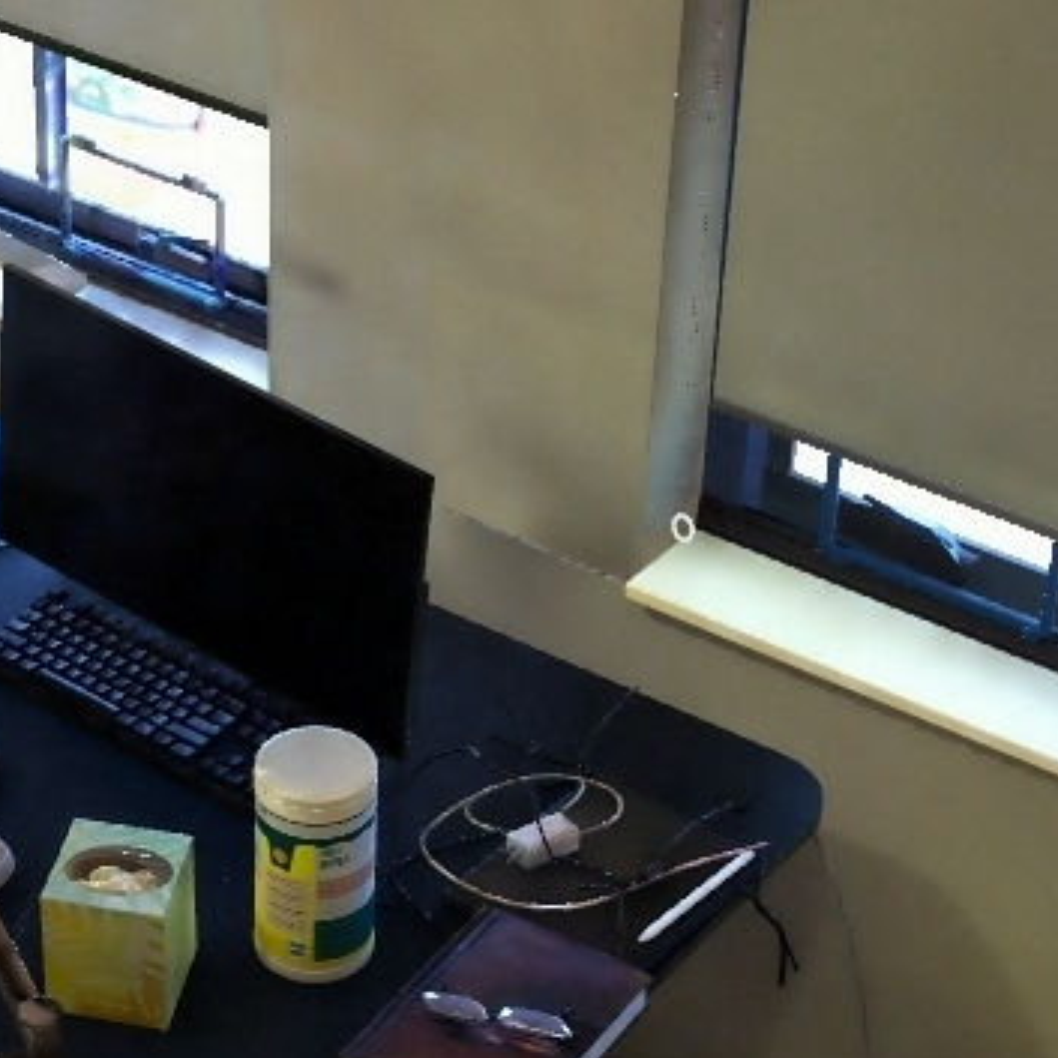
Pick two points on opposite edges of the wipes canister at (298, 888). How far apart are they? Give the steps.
Actual size ≈ 10.6 cm
Edges: (254, 888), (373, 888)
Size in pixels = 373 − 254 = 119 px
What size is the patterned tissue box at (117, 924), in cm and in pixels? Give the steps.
Actual size ≈ 17.1 cm
Edges: (102, 1018), (134, 827)
Size in pixels = √((134 − 102)² + (1018 − 827)²) = 194 px
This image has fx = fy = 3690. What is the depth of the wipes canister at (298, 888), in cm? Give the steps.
Depth = focal length × actual size / size in pixels = 3690 × 10.6 / 119 = 328.7 cm
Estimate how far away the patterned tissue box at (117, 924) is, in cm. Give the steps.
Depth = focal length × actual size / size in pixels = 3690 × 17.1 / 194 = 325.3 cm
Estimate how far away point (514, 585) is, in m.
3.849
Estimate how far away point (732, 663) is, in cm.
370.2
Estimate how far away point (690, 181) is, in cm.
350.4
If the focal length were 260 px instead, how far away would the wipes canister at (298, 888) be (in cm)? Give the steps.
Depth = focal length × actual size / size in pixels = 260 × 10.6 / 119 = 23.2 cm
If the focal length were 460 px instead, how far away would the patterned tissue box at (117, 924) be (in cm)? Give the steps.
Depth = focal length × actual size / size in pixels = 460 × 17.1 / 194 = 40.5 cm
